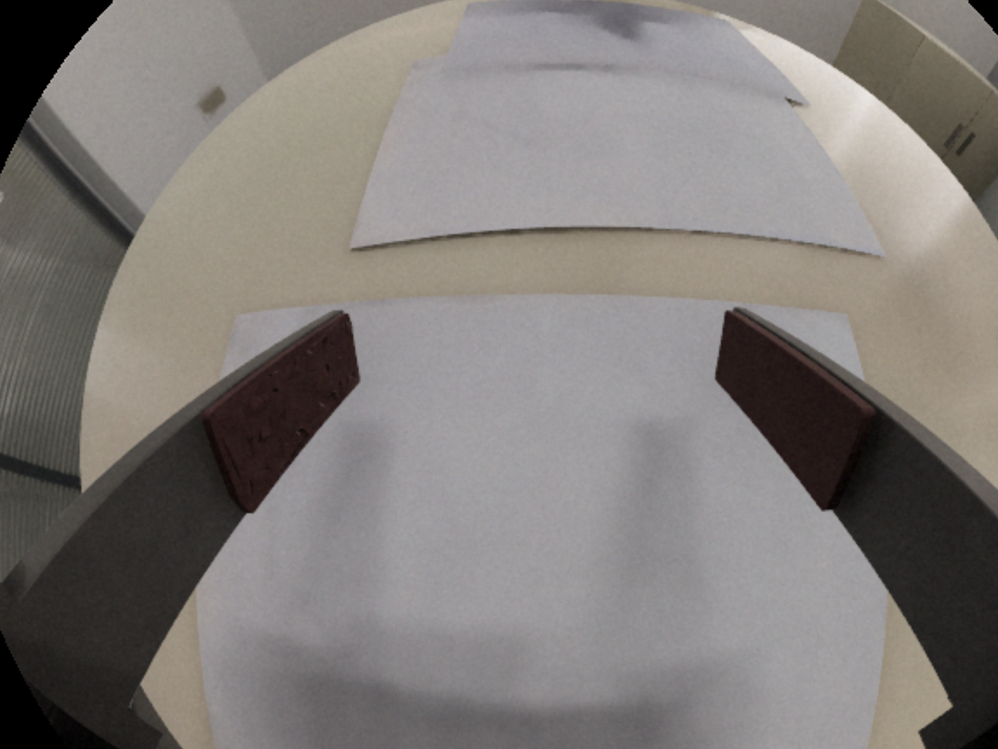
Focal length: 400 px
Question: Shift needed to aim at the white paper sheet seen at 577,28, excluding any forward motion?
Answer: 3.3 cm to the right; 20.5 cm up.

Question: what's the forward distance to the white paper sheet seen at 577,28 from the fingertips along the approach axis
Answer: 26.6 cm.

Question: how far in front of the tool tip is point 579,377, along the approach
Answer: 3.6 cm.

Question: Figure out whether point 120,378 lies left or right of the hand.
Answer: Left.

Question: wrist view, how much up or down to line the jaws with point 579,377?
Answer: 2.5 cm down.

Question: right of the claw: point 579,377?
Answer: Yes.

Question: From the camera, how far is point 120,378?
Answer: 14.7 cm.

